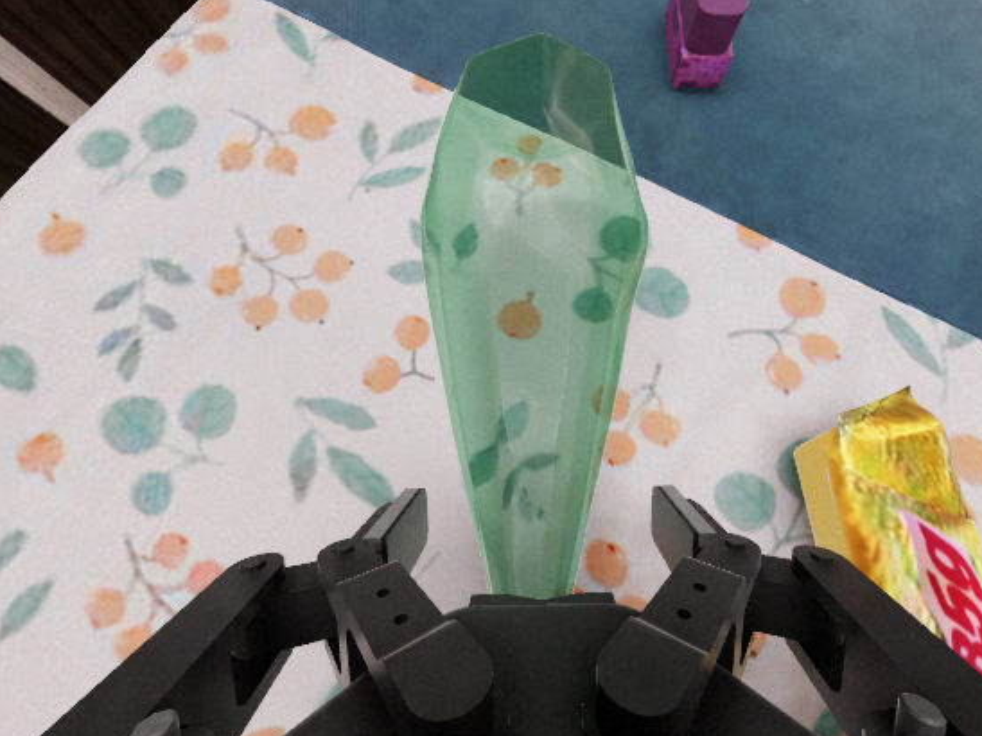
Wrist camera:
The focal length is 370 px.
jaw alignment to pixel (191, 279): 20.0 cm left; 9.8 cm up
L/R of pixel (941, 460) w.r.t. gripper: Right
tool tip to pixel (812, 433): 16.0 cm
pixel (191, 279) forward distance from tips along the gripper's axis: 8.5 cm
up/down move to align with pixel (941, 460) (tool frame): 1.4 cm up
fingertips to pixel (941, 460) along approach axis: 0.6 cm
